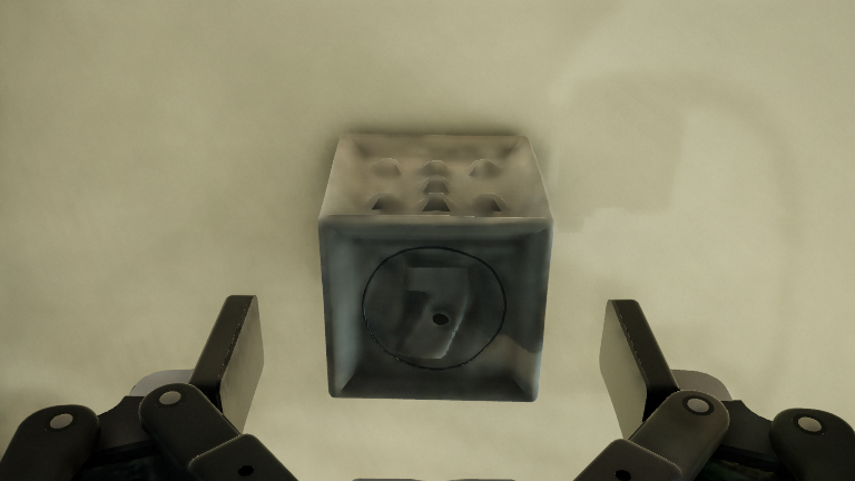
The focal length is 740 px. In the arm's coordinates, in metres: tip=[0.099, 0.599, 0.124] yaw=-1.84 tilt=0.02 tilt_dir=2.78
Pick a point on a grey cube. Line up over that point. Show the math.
Grey cube: at (440, 316)
Where the gripper would land: (429, 233)
Gap right in the image ≈ 0.004 m
Gap up in the image ≈ -0.022 m
Image right, in the arm's axes = (cos(yaw), sin(yaw)) = (cos(-1.84), sin(-1.84)) = (-0.266, -0.964)
Image up, in the arm's axes = (-sin(yaw), cos(yaw)) = (0.964, -0.266)
Move = gap right × image right + gap up × image up = 0.004 × (-0.266, -0.964) + (-0.022) × (0.964, -0.266) = (-0.022, 0.002) m
New position = tip + move = (0.099, 0.599) + (-0.022, 0.002) = (0.077, 0.601) m
Length of the move = √((-0.022)² + 0.002²) = 0.022 m
Lined up already (within 0.02 m)? 0.022 ≥ 0.02, so no
